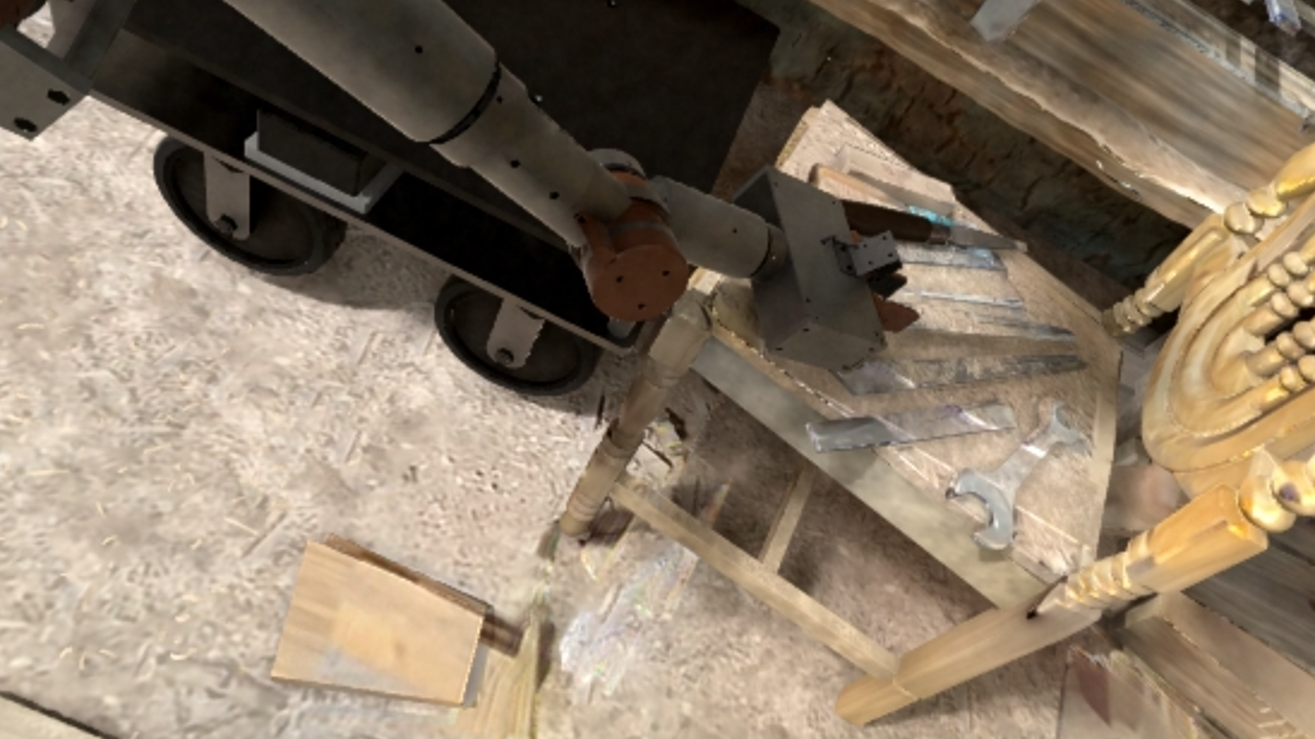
> Please tell me the depth of the light brown wood block located at <435, 637> as seen from the camera. I need it in mm.
The camera is 792 mm from the light brown wood block located at <435, 637>.
> How far does the camera sit from the short flat metal bar located at <908, 421> (mm)?
The camera is 683 mm from the short flat metal bar located at <908, 421>.
> What depth does the camera see the flat metal strip located at <958, 260> at (mm)?
I'd estimate 843 mm.
> Please, the length of the light brown wood block located at <435, 637> (mm)?
Roughly 169 mm.
